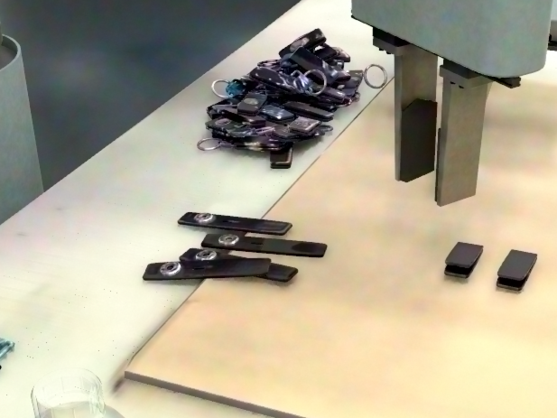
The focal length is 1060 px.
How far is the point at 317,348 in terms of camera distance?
26.50 inches

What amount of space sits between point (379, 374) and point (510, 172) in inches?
11.87

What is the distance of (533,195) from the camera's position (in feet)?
2.782

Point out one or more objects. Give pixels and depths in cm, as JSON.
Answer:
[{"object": "black strap", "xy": [260, 227], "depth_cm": 80.9}]

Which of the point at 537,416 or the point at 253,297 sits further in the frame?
the point at 253,297

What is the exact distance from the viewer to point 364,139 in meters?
0.952

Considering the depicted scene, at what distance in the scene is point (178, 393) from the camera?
0.649m

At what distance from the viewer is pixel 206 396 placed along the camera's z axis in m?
0.640

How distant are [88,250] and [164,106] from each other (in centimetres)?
28.2

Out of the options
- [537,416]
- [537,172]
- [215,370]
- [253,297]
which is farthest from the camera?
[537,172]

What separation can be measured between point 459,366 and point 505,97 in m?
0.444

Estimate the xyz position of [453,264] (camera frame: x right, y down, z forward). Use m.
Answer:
(0.121, 0.038, 0.733)

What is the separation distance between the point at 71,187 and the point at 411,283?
1.054ft

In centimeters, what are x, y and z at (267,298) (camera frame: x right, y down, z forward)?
(-0.7, 6.1, 72.7)

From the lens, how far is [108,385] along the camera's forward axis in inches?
25.91

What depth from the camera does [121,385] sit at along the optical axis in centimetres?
65.8

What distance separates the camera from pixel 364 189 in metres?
0.867

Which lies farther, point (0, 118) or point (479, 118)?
point (0, 118)
